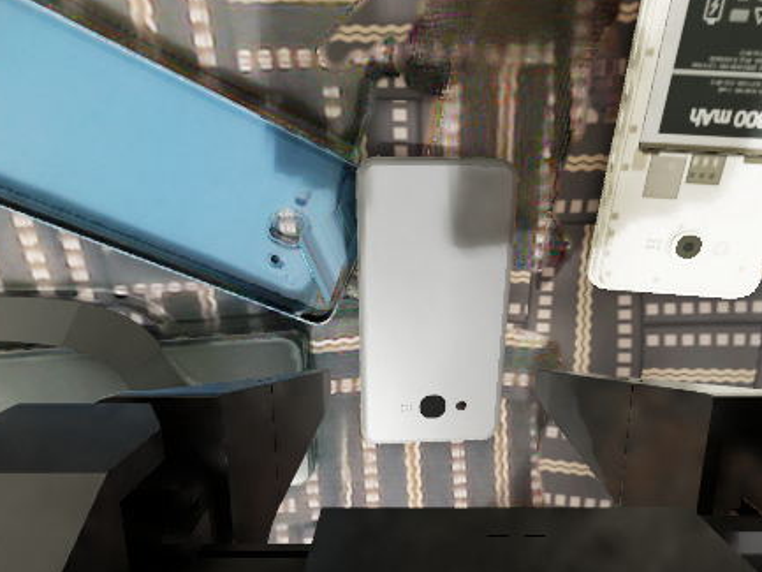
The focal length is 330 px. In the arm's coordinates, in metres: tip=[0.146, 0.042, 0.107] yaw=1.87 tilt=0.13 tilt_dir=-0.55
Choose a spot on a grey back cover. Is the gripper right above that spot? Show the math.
Grey back cover: at (426, 293)
Going straight down, the gripper lands at: (433, 351)
Offset right in the image: about -0.004 m
Offset up in the image: about 0.030 m
Image right, in the arm's axes = (cos(yaw), sin(yaw)) = (cos(1.87), sin(1.87)) = (-0.295, 0.956)
Image up, in the arm's axes = (-sin(yaw), cos(yaw)) = (-0.956, -0.295)
Move = offset right * image right + offset up * image up = -0.004 * (-0.295, 0.956) + 0.030 * (-0.956, -0.295) = (-0.027, -0.013) m
New position = tip + move = (0.146, 0.042) + (-0.027, -0.013) = (0.119, 0.029) m
Distance to move = sqrt((-0.027)^2 + (-0.013)^2) = 0.030 m
Lined up (within 0.02 m)? 0.030 >= 0.02, so no
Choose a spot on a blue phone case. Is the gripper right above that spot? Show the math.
Blue phone case: at (102, 132)
Going straight down, the gripper lands at: (433, 351)
Offset right in the image: about -0.139 m
Offset up in the image: about 0.099 m
Image right, in the arm's axes = (cos(yaw), sin(yaw)) = (cos(1.87), sin(1.87)) = (-0.295, 0.956)
Image up, in the arm's axes = (-sin(yaw), cos(yaw)) = (-0.956, -0.295)
Move = offset right * image right + offset up * image up = -0.139 * (-0.295, 0.956) + 0.099 * (-0.956, -0.295) = (-0.054, -0.162) m
New position = tip + move = (0.146, 0.042) + (-0.054, -0.162) = (0.092, -0.120) m
Distance to move = sqrt((-0.054)^2 + (-0.162)^2) = 0.171 m
Lined up (within 0.02 m)? 0.171 >= 0.02, so no
